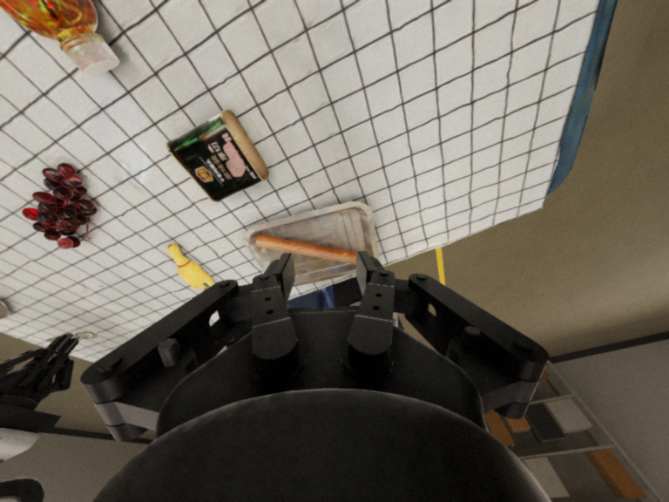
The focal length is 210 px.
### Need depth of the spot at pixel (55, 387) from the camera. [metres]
It's about 0.441 m away.

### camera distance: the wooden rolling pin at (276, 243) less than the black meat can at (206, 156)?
no

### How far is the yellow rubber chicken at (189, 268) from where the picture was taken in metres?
Its depth is about 0.435 m.

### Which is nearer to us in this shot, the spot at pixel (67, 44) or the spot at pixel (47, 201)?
The spot at pixel (67, 44), it seems.

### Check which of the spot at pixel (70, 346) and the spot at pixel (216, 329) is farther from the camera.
The spot at pixel (70, 346) lies farther out.

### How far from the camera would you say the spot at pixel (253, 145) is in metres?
The camera is 0.311 m from the spot at pixel (253, 145).

